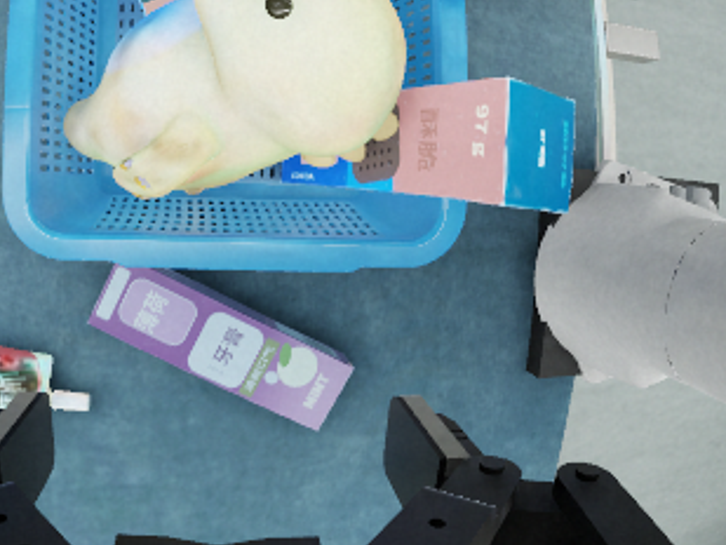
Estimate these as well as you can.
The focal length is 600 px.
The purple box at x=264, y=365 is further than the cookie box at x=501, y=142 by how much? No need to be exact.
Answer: The range offset of the purple box at x=264, y=365 beyond the cookie box at x=501, y=142 is 17 centimeters.
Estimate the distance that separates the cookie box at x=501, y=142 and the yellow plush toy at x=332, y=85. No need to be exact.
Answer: The real-world distance between the cookie box at x=501, y=142 and the yellow plush toy at x=332, y=85 is approximately 8 centimeters.
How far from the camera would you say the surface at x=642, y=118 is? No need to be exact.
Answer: The camera sees the surface at x=642, y=118 at a depth of 136 centimeters.
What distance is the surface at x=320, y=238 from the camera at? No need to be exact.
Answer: From the viewpoint of this photo, the surface at x=320, y=238 is 33 centimeters away.
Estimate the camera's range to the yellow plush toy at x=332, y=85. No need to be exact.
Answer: The camera sees the yellow plush toy at x=332, y=85 at a depth of 25 centimeters.
